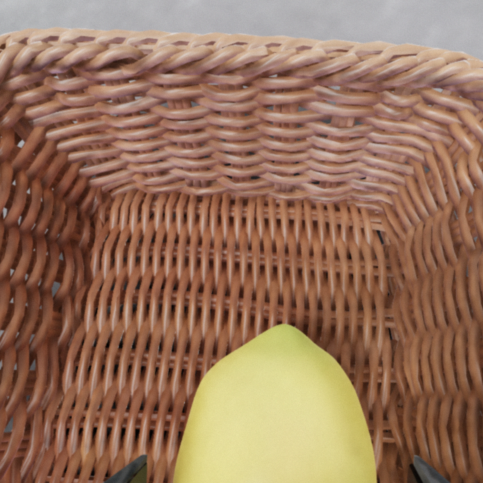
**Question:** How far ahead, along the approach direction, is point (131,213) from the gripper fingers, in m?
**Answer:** 0.079m

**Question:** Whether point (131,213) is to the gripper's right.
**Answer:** no

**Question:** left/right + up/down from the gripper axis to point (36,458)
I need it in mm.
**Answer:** left by 89mm, down by 18mm

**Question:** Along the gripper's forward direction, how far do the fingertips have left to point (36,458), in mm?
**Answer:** 32mm

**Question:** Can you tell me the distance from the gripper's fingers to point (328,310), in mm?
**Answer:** 64mm

